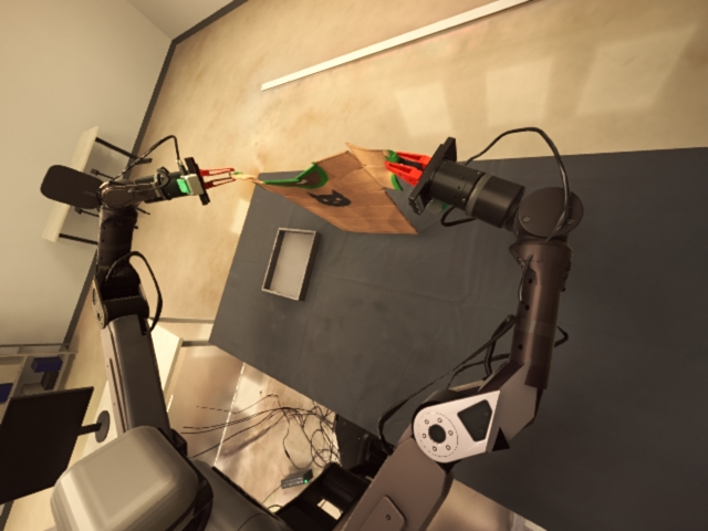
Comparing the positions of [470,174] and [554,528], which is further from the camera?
[554,528]

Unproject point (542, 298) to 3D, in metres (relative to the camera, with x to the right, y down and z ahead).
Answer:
(0.203, 0.035, 0.280)

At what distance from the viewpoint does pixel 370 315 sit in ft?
2.889

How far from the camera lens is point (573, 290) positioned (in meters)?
0.633

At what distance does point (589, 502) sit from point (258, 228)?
1380 millimetres

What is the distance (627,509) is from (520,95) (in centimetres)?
206.3

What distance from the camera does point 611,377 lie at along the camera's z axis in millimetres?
570

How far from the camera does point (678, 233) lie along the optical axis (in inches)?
22.34

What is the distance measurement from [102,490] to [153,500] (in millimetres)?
70

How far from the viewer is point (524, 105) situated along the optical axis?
167.7cm

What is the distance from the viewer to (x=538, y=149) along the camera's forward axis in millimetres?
1582

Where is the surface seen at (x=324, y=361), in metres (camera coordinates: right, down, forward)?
(-0.105, 0.341, 0.928)

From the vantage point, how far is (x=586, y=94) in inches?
59.84

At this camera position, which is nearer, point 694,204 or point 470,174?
point 470,174

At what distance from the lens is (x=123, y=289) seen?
0.638m

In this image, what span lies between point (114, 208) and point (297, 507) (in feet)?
3.249

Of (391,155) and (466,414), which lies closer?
(466,414)
